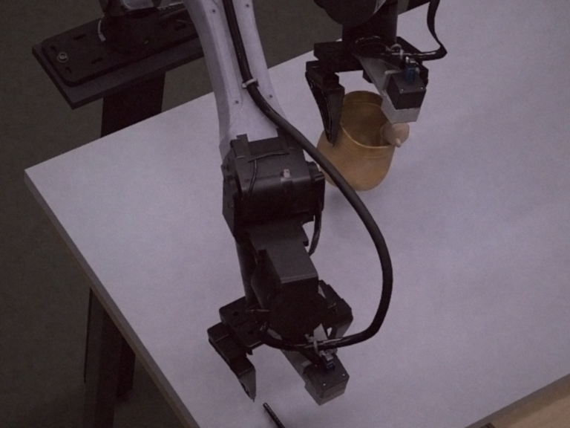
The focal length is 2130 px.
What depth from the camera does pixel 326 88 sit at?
7.212 feet

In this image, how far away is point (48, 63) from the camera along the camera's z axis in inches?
94.74

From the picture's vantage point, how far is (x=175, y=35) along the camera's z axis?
8.005ft

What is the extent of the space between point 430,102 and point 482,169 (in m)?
0.108

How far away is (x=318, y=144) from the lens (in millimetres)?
2296

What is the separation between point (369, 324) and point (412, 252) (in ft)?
0.361

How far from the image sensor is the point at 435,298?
229.2cm

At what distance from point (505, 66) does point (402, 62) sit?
391mm

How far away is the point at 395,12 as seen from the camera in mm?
2199

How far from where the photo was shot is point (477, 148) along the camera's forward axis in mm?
2423

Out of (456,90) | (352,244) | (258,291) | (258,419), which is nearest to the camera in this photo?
(258,291)

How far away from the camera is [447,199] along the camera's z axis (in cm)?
237.5

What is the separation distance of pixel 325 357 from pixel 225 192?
18.1 cm

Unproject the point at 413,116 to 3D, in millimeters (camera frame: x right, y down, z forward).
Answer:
(130, -99, 2161)

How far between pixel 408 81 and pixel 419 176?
0.269 meters

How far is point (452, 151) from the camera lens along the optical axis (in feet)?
7.929

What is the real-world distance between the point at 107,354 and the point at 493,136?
0.540 meters

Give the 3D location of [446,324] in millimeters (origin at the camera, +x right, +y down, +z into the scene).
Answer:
(172, 118, 2274)

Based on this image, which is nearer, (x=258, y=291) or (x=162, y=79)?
(x=258, y=291)

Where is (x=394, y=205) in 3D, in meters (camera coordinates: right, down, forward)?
(0.121, -0.009, 2.361)

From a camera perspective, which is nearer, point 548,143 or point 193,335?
point 193,335

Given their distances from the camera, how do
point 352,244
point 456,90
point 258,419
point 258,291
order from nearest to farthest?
point 258,291 < point 258,419 < point 352,244 < point 456,90

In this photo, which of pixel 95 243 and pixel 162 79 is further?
pixel 162 79
